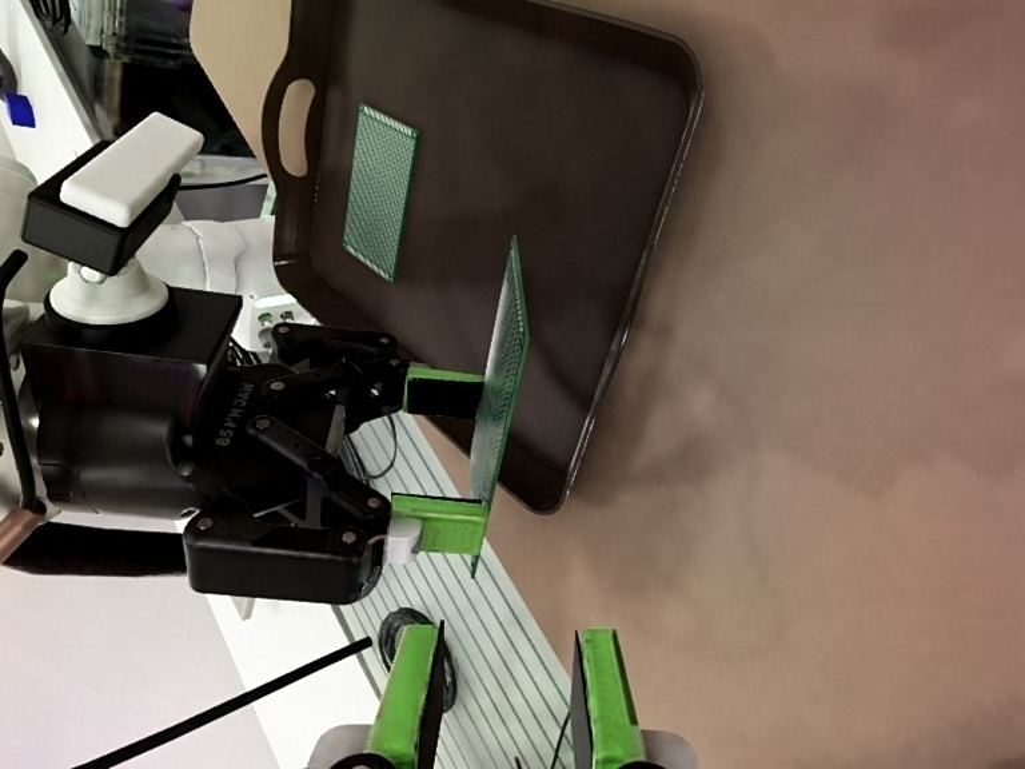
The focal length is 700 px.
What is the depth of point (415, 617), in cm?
89.7
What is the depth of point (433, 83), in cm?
48.7
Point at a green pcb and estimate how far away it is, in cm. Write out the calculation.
Pixel: (369, 187)
Edge pixels: (370, 268), (389, 117)
Apparent span = √((389 − 370)² + (268 − 117)²) = 152 px
Physical span ≈ 11.9 cm
Distance from the camera = focal length × physical span ÷ apparent span = 700 × 11.9 ÷ 152 = 54.8 cm
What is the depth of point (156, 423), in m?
0.252
